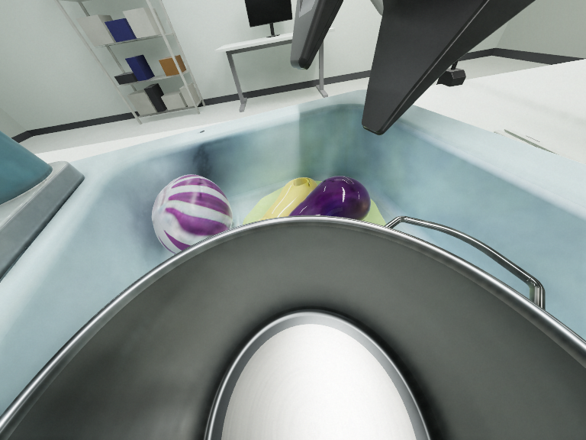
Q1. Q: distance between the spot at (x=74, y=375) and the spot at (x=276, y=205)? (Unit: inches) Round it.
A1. 4 inches.

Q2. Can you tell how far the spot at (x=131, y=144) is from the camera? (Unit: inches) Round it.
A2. 17 inches.

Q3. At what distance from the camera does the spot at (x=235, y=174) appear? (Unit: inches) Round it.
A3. 6 inches.

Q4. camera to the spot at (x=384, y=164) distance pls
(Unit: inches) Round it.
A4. 5 inches.

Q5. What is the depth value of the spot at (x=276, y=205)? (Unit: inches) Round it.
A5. 5 inches.

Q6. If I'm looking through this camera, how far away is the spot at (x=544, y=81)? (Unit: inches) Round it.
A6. 15 inches.

